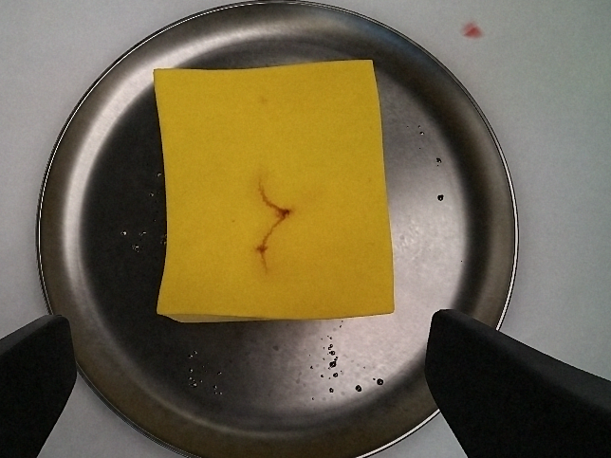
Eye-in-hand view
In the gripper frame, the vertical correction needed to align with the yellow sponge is 2 cm up.
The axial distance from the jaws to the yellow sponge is 8 cm.
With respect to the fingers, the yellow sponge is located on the right.
